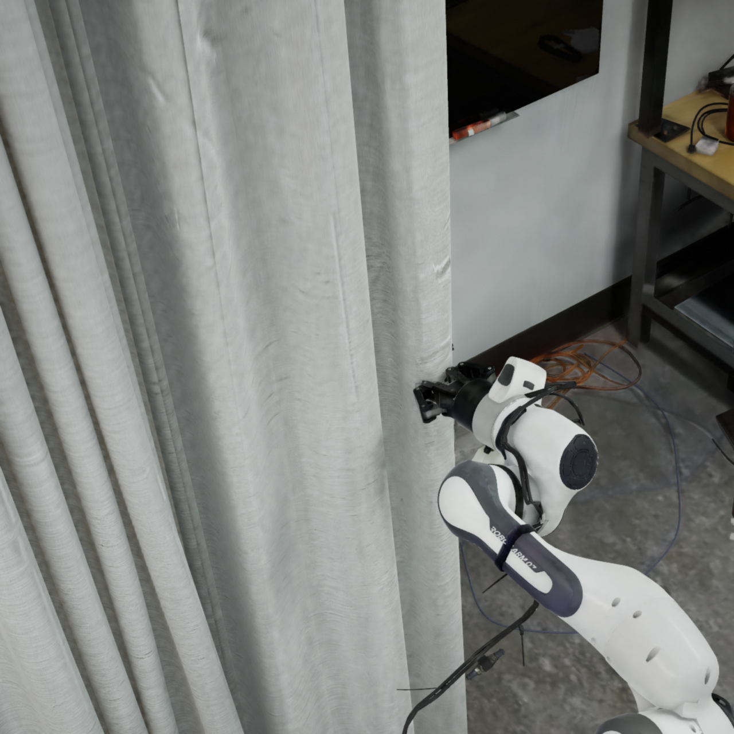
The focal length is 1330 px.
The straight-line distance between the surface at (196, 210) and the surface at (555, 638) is 217 cm.
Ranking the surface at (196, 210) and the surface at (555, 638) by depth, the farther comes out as the surface at (555, 638).
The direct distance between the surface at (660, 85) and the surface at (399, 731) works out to 199 cm.
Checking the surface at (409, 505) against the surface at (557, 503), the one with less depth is the surface at (557, 503).
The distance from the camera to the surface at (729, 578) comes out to 351 cm.
